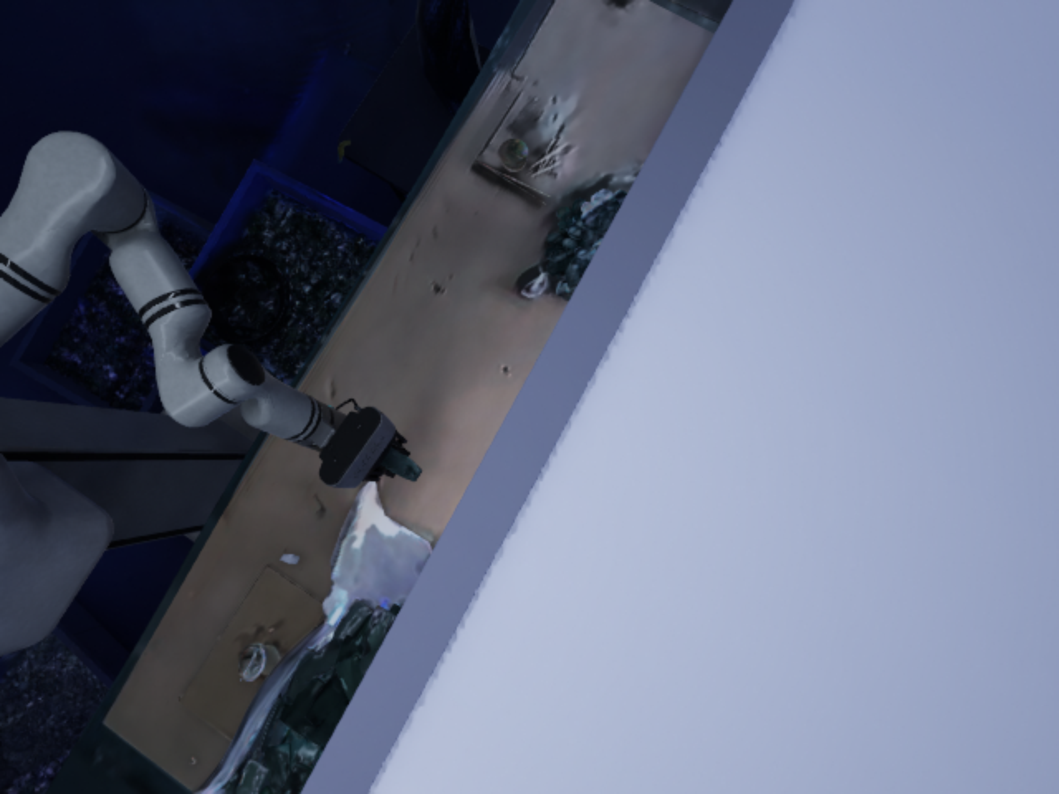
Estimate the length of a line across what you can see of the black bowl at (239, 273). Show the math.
True span ≈ 19.5 cm
Edges: (245, 254), (245, 343)
Span in the image = 343 − 254 = 89 px
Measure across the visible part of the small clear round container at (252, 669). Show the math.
True span ≈ 5.9 cm
Edges: (243, 679), (261, 643)
Span in the image = √((261 − 243)² + (679 − 643)²) = 40 px
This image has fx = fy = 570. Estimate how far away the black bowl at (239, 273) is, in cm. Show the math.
Distance = focal length × true span / span in the image = 570 × 19.5 / 89 = 124.9 cm
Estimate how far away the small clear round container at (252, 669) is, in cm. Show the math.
Distance = focal length × true span / span in the image = 570 × 5.9 / 40 = 84.1 cm
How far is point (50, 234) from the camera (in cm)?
50.6
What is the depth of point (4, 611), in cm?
67.0
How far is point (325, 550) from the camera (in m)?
0.919
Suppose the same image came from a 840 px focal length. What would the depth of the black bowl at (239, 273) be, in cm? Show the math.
Distance = focal length × true span / span in the image = 840 × 19.5 / 89 = 184.0 cm
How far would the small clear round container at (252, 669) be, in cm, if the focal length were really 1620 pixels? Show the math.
Distance = focal length × true span / span in the image = 1620 × 5.9 / 40 = 238.9 cm
